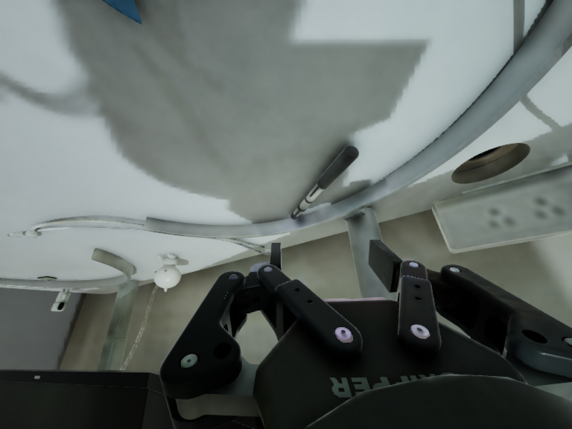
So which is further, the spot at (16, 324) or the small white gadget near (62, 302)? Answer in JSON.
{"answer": "spot at (16, 324)"}
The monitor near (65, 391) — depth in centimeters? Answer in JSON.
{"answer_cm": 36.2}
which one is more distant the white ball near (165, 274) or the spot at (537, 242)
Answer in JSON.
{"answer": "white ball near (165, 274)"}
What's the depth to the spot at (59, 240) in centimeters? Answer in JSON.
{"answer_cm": 34.0}
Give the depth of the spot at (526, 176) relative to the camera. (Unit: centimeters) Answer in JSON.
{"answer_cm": 23.7}
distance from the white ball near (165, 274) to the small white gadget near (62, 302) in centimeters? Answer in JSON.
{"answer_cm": 48.0}
